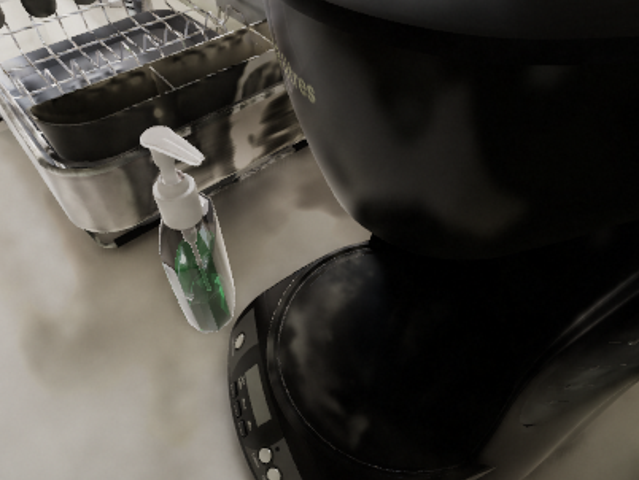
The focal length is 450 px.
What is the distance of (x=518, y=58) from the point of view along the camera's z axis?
0.080m

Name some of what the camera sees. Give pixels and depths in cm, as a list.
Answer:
- bottle [182, 250]: 29.8 cm
- dish rack [123, 196]: 35.0 cm

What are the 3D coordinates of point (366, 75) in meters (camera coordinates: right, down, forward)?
(0.010, -0.036, 0.099)

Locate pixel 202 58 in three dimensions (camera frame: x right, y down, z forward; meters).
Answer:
(-0.104, -0.160, 0.392)

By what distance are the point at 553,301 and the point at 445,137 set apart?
7.92 inches

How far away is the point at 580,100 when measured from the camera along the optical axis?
0.087m

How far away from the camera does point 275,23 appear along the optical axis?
118mm

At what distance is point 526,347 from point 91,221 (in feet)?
1.109

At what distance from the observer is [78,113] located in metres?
0.350

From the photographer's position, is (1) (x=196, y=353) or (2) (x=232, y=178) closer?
(1) (x=196, y=353)

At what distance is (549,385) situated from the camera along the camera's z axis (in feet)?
0.545

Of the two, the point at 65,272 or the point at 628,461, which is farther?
the point at 65,272

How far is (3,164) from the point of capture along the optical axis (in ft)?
1.656

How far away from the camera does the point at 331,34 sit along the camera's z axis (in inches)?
3.89

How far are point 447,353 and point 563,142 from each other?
242mm

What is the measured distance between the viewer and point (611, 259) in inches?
8.19

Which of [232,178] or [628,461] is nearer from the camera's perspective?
[628,461]
